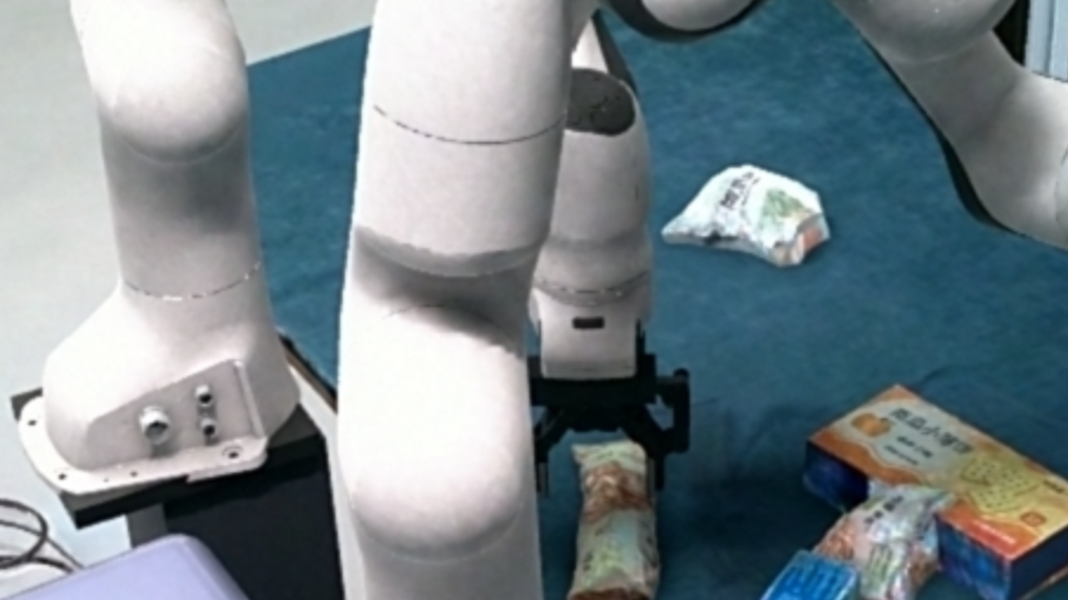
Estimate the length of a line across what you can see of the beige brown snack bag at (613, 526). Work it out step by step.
Physical size: about 5.5 cm
Edge pixels: (579, 526), (654, 528)
Size in pixels = sqrt((654 - 579)^2 + (528 - 526)^2) = 75 px
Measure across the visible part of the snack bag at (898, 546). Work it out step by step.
Physical size: about 7.7 cm
Edge pixels: (838, 519), (937, 564)
Size in pixels = sqrt((937 - 838)^2 + (564 - 519)^2) = 109 px
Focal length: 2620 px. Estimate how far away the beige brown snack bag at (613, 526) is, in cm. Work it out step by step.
Distance = focal length * physical size / size in pixels = 2620 * 5.5 / 75 = 192.1 cm
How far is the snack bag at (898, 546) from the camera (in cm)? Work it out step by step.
Distance = focal length * physical size / size in pixels = 2620 * 7.7 / 109 = 185.1 cm
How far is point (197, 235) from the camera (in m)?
1.939
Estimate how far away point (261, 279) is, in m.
2.012
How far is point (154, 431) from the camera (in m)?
2.009
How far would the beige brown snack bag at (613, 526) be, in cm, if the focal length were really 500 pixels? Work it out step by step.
Distance = focal length * physical size / size in pixels = 500 * 5.5 / 75 = 36.7 cm
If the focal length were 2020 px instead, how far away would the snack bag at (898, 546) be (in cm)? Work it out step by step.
Distance = focal length * physical size / size in pixels = 2020 * 7.7 / 109 = 142.7 cm
